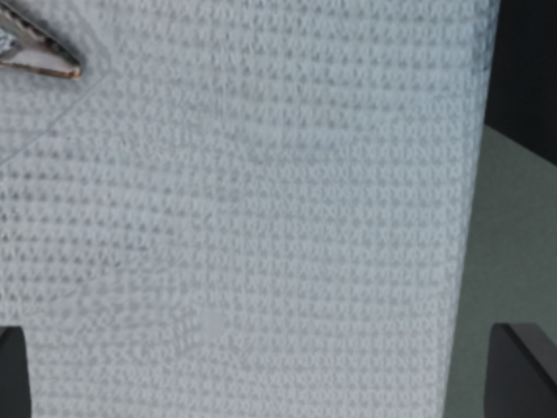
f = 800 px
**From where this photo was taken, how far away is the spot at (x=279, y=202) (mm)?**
452 mm

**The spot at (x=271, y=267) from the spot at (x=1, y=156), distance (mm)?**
163 mm

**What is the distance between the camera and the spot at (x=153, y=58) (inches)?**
16.8 in

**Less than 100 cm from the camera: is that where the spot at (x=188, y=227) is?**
yep

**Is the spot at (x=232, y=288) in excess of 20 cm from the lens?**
yep

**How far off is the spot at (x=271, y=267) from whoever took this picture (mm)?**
462 mm

